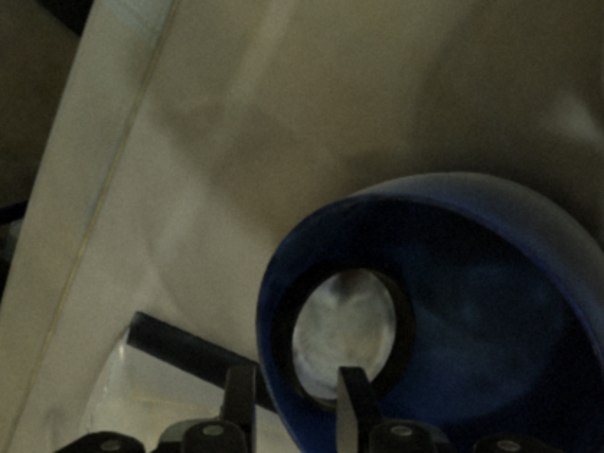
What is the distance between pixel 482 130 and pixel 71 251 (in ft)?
0.729

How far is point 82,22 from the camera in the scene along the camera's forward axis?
5.877ft

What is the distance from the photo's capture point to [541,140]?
0.695ft

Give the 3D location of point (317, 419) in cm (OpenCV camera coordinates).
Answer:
(0.5, 6.5, 24.2)

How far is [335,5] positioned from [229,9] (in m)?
0.043

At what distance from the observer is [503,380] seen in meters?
0.238

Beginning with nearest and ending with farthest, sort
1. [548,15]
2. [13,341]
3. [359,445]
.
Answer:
1. [359,445]
2. [548,15]
3. [13,341]

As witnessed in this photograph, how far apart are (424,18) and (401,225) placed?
68 millimetres

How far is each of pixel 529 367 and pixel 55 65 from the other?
1.897m

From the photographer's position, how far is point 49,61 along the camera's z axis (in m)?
1.915

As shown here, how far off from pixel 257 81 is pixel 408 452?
16.8 cm

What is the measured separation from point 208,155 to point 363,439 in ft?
0.547

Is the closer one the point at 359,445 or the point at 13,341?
the point at 359,445

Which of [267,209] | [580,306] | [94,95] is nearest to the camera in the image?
[580,306]

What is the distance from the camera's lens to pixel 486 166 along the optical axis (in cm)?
22.3

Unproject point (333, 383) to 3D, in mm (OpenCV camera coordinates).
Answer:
(10, 53, 241)

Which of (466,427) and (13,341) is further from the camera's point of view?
(13,341)

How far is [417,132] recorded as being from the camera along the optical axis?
23.3 cm

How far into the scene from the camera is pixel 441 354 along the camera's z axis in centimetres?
24.8

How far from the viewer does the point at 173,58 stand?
0.279 m

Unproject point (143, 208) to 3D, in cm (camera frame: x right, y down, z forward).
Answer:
(-7.1, -0.8, 31.5)

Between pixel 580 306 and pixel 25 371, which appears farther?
pixel 25 371

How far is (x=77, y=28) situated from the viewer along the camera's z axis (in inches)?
71.24
